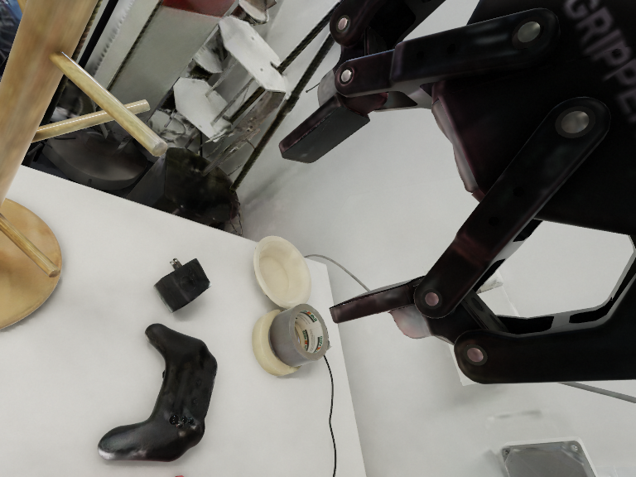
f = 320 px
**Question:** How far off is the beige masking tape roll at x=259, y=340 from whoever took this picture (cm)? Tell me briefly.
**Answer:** It's about 55.1 centimeters away.

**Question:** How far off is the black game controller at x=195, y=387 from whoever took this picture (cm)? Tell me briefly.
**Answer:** It's about 41.2 centimeters away.

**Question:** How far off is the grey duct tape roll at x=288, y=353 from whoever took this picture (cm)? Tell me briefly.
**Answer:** It's about 54.7 centimeters away.

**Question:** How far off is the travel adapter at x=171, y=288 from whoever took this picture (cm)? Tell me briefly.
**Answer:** It's about 44.7 centimeters away.

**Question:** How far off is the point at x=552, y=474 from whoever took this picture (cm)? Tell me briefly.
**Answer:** It's about 42.9 centimeters away.

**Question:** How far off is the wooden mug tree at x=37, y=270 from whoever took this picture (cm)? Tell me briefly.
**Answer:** It's about 36.9 centimeters away.

